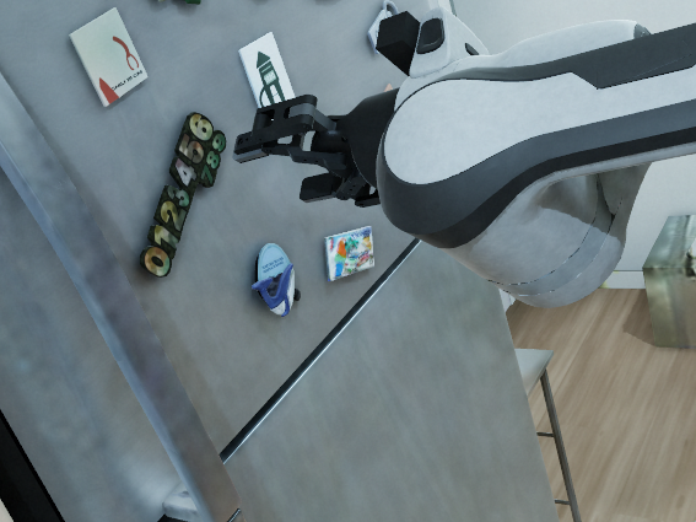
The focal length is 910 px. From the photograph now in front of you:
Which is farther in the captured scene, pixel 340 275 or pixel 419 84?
pixel 340 275

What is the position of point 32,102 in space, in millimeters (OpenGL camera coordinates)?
(-237, 119, -679)

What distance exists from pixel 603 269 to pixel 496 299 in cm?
79.1

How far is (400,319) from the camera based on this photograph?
1118 millimetres

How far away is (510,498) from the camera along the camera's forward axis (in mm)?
1377

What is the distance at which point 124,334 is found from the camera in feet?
2.249

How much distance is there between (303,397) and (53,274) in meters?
0.345

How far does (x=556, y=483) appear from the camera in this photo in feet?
7.876

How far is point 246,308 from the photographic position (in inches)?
34.44

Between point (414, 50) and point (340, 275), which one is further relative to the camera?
point (340, 275)

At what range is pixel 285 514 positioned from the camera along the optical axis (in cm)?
92.9

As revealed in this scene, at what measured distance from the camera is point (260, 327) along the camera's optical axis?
2.929 feet

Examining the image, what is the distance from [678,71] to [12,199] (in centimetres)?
46.8

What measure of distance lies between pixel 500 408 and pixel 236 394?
23.53 inches

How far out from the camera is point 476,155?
0.469 metres

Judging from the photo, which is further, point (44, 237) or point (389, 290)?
point (389, 290)

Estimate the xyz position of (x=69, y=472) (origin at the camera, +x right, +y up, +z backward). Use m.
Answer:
(-0.225, -0.171, -0.724)

